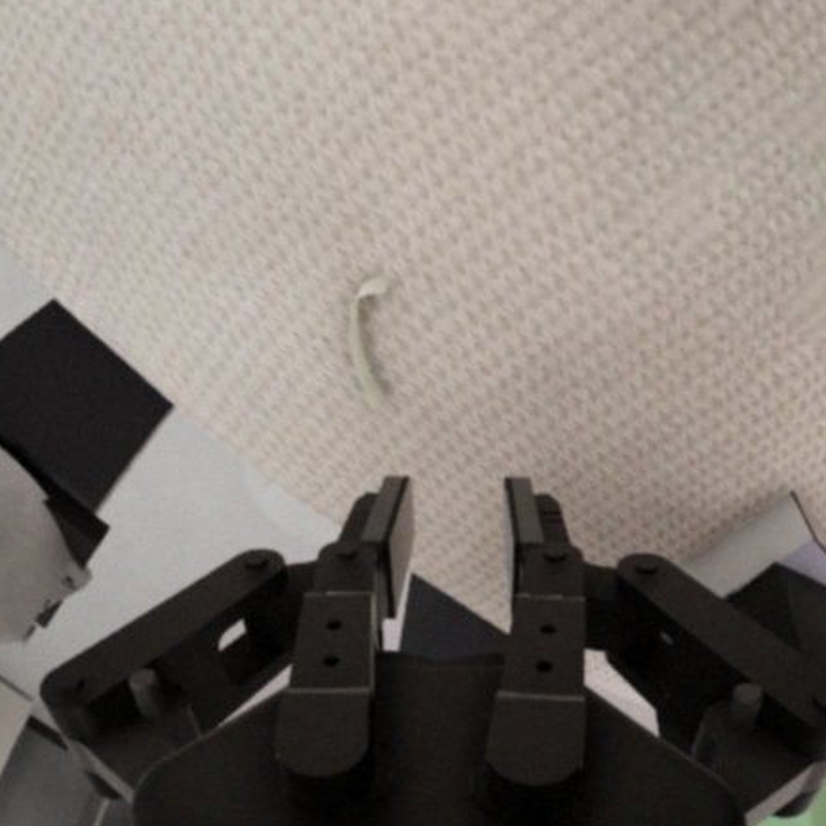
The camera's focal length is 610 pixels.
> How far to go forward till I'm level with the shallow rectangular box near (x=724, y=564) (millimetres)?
Approx. 132 millimetres.
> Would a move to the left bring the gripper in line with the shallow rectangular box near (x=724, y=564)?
No.
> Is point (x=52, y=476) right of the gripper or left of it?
Left.
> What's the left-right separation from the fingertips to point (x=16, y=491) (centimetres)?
29.8 centimetres left.
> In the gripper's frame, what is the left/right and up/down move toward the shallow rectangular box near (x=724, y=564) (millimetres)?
144 millimetres right / 111 millimetres down.
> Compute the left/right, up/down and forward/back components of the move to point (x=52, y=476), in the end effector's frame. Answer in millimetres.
288 millimetres left / 82 millimetres down / 163 millimetres forward.
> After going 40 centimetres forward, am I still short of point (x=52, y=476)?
No.
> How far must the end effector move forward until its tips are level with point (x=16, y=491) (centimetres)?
Approx. 13.3 centimetres.
